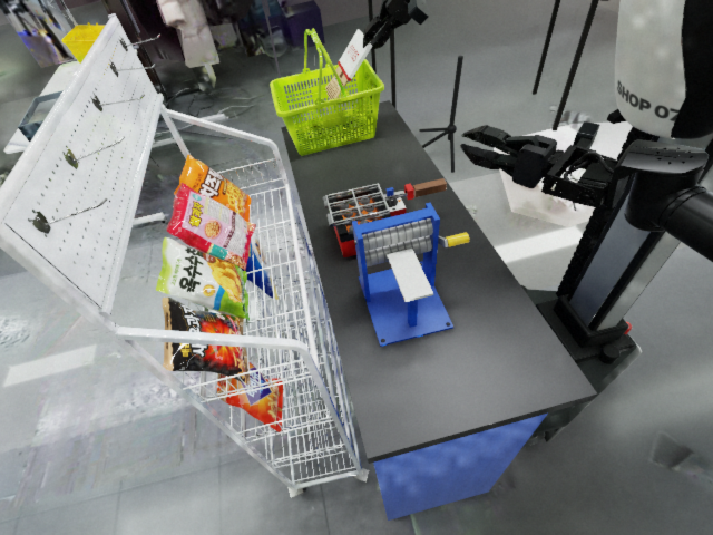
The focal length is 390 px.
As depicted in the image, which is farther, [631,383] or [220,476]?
[631,383]

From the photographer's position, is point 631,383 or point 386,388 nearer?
point 386,388

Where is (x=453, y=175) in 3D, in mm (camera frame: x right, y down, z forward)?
(637, -606, 2600)

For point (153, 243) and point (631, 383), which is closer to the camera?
point (631, 383)

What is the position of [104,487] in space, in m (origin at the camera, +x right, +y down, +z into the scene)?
(-1.042, 0.908, 1.533)

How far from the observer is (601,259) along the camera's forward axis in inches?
48.21

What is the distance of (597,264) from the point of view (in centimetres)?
124.5

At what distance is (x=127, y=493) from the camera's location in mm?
1513

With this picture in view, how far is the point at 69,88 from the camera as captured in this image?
1.897ft

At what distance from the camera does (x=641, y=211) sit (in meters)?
0.65

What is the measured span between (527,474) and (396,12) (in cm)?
158.5

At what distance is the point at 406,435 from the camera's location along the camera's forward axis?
71.3cm

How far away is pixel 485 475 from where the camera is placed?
117.3 centimetres

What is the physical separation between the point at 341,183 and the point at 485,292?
1.845ft

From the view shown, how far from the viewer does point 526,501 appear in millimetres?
1399

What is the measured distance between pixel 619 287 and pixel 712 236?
692 millimetres

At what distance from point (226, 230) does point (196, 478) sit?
1138 millimetres
